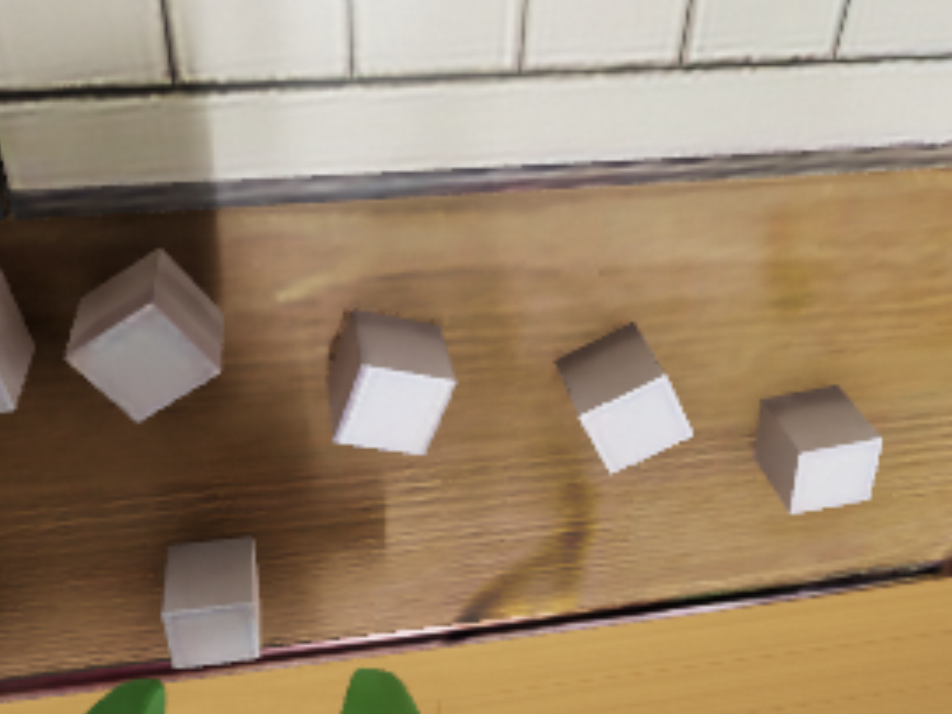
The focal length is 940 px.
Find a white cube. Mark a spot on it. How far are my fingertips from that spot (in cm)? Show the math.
Where the fingertips would meet: at (285, 705), depth ≈ 10.4 cm
White cube: at (194, 593), depth ≈ 11.5 cm
Ahead = object depth − fingertip depth = 11.5 − 10.4 = 1.1 cm
Right of the fingertips ≈ -1.3 cm
Down from the fingertips ≈ -0.9 cm
Distance = √(ahead² + right² + down²) = √(1.1² + (-1.3)² + (-0.9)²) = 1.9 cm
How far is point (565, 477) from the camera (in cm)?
12.6
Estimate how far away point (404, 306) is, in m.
0.107
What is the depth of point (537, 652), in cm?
138.9
